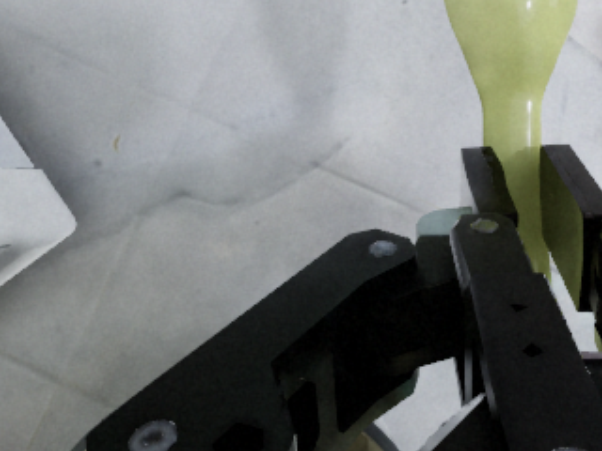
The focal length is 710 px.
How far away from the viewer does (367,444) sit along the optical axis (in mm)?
266

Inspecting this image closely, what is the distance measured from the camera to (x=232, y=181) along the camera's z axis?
27.6 centimetres

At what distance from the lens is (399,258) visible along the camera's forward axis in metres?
0.117

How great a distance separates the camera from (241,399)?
0.303ft

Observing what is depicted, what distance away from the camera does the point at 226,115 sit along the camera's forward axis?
27.5 cm

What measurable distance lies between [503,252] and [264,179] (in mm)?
168

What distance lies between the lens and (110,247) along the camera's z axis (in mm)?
283

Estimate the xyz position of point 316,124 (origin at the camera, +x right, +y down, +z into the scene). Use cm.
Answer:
(0.7, -3.9, 27.1)

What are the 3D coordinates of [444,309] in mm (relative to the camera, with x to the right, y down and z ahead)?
(24, 14, 121)

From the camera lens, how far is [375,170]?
269mm

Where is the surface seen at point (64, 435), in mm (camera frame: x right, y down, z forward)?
(-82, 72, 288)

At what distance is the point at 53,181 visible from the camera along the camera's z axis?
284 mm

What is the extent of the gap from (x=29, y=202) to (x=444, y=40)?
154 millimetres

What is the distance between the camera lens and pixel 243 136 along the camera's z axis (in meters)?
0.274
